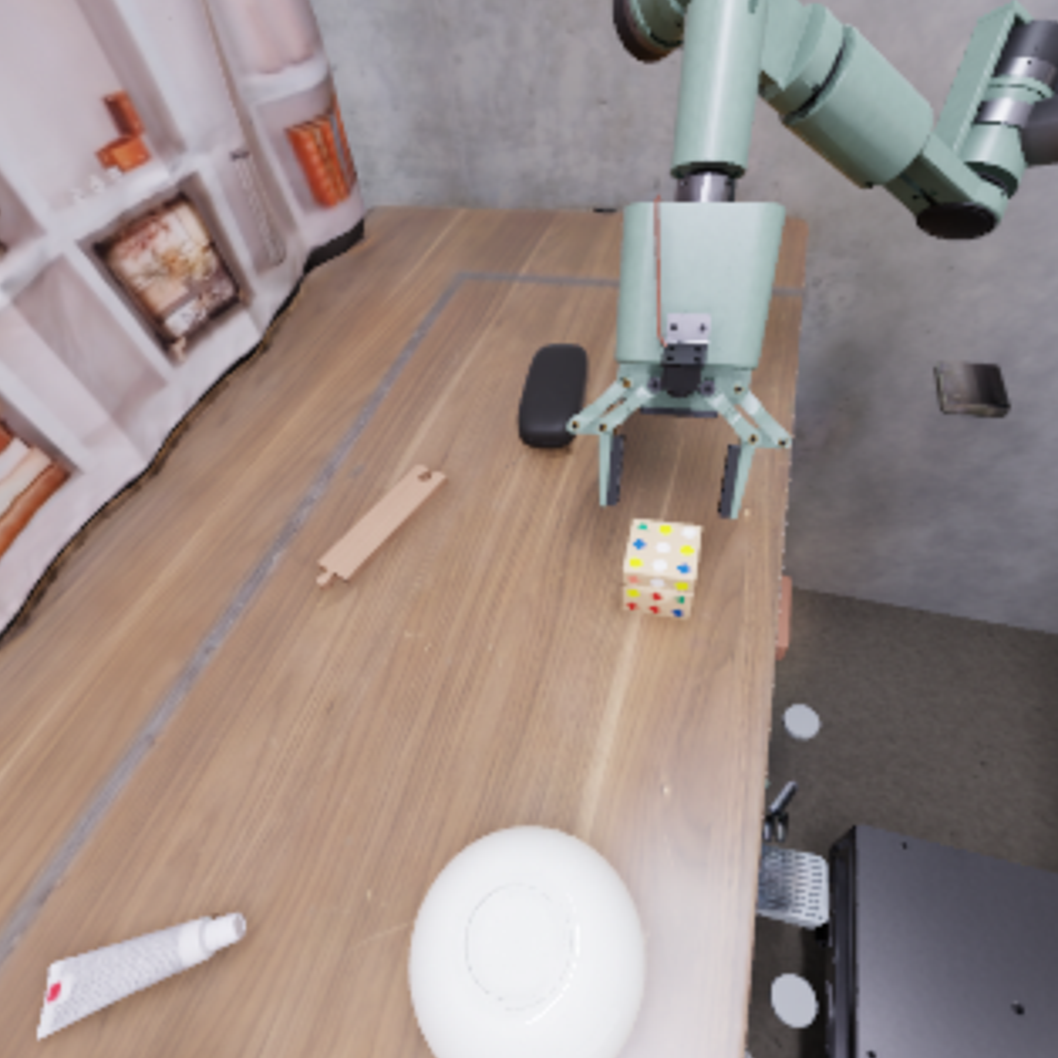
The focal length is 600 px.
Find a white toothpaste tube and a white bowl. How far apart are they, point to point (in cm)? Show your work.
White toothpaste tube: at (79, 999), depth ≈ 35.9 cm
White bowl: at (517, 1022), depth ≈ 29.6 cm
Difference in the image plane ≈ 26.9 cm
Depth difference = 35.9 − 29.6 = 6.3 cm
Distance = √(difference in the image plane² + depth difference²) = √(26.9² + 6.3²) = 27.6 cm
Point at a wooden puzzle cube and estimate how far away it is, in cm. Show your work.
Pixel: (665, 584)
Edges: (655, 613), (665, 522)
Apparent span = √((665 − 655)² + (613 − 522)²) = 92 px
True span ≈ 7.4 cm
Distance from the camera = focal length × true span ÷ apparent span = 600 × 7.4 ÷ 92 = 48.3 cm
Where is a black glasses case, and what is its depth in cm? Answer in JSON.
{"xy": [550, 392], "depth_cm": 62.6}
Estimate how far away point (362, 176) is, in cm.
104.9
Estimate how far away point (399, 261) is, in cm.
93.1
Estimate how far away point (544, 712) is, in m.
0.458
